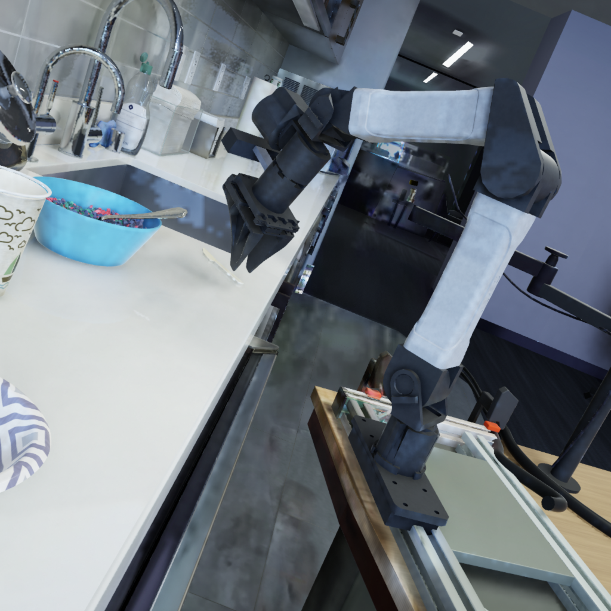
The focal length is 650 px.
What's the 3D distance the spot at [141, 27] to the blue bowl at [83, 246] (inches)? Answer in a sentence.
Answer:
The Euclidean distance from the spot at [141, 27] to the blue bowl at [83, 246] measures 44.3 inches.
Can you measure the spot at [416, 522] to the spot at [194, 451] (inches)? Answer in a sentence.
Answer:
The distance separating the spot at [416, 522] and the spot at [194, 451] is roughly 10.5 inches.
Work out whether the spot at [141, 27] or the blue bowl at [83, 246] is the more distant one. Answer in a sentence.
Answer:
Comparing the blue bowl at [83, 246] and the spot at [141, 27], the more distant object is the spot at [141, 27].
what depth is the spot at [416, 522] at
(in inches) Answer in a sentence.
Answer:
The estimated depth of the spot at [416, 522] from the camera is 28.4 inches.
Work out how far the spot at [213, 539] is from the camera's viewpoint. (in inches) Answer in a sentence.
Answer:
The spot at [213, 539] lies at roughly 70.0 inches from the camera.
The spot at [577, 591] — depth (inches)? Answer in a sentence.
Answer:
From the lens, the spot at [577, 591] is about 29.1 inches away.
